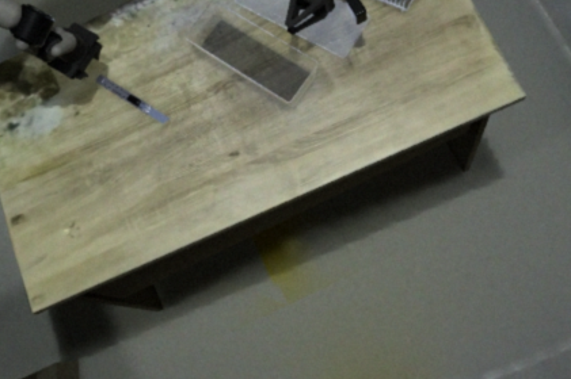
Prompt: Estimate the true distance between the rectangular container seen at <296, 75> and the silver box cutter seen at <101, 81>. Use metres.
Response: 0.44 m

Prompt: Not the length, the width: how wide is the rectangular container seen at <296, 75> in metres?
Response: 0.11 m

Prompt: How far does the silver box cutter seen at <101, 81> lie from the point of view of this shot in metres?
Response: 1.62 m

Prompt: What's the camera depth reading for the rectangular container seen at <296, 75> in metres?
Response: 1.53 m

